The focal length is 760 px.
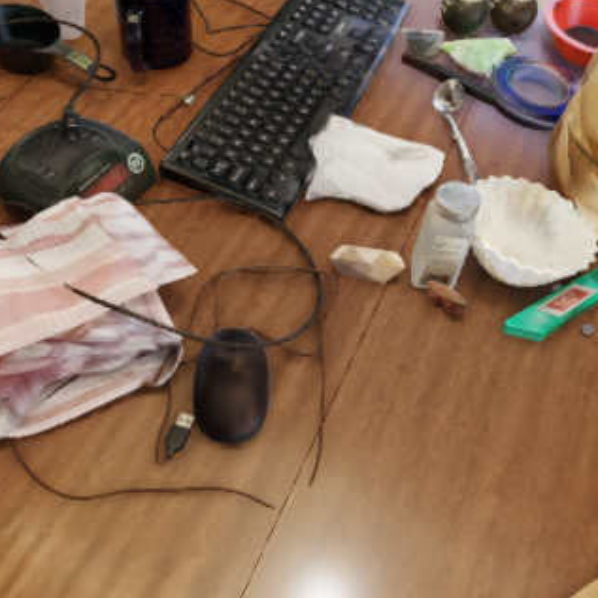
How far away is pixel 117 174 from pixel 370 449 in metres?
0.360

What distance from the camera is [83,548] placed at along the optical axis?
0.563 meters

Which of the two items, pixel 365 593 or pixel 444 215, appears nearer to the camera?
pixel 365 593

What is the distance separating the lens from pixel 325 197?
801 millimetres

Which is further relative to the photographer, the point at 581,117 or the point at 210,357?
the point at 581,117

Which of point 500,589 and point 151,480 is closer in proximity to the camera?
point 500,589

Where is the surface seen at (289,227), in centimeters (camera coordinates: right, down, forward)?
(-0.8, -7.2, 77.8)

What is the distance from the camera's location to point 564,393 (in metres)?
0.680

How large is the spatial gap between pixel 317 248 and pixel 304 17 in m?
0.354

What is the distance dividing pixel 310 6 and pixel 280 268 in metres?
0.417

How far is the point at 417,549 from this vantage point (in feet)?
1.898

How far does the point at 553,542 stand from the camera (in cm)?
59.0

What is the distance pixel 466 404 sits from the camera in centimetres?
66.4

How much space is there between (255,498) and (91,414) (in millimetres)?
152

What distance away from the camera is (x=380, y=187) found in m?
0.801

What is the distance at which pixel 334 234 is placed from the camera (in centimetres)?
77.7

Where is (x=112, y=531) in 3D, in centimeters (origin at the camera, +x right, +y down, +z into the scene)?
(-13.8, 17.3, 57.2)
